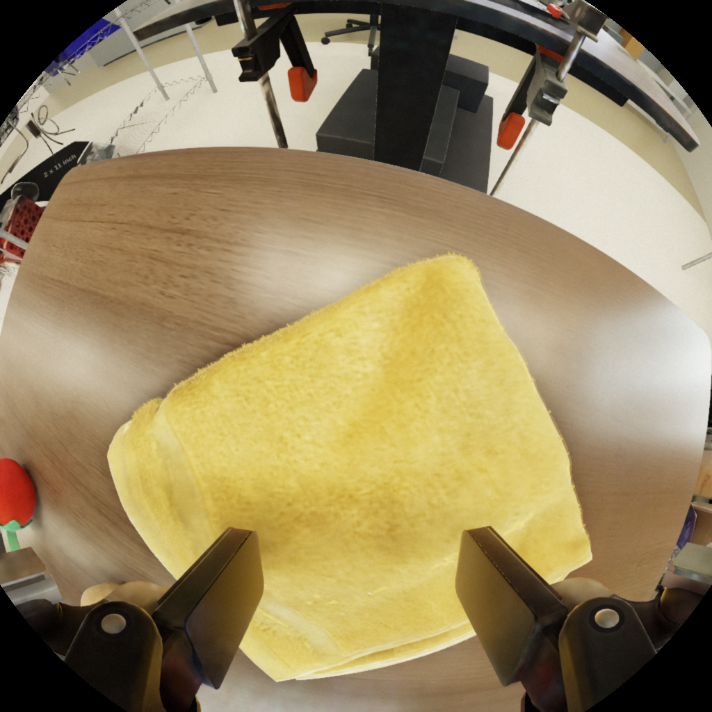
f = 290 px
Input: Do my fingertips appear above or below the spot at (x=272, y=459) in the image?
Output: below
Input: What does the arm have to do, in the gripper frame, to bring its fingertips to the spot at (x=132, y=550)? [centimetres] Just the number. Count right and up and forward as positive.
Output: -12.6, -5.2, 4.5
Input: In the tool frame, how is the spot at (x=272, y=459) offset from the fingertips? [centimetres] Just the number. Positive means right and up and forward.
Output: -3.1, 1.9, 3.2
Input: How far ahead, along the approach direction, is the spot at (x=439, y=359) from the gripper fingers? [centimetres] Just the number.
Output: 2.1
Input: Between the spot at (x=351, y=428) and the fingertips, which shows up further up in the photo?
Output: the spot at (x=351, y=428)
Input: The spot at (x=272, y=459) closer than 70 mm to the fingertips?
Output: yes
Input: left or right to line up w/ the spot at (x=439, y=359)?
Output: right
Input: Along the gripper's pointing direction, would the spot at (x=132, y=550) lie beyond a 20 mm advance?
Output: yes
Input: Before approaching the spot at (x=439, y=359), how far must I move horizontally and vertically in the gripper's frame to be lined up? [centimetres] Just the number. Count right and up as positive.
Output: 2.6, 5.4
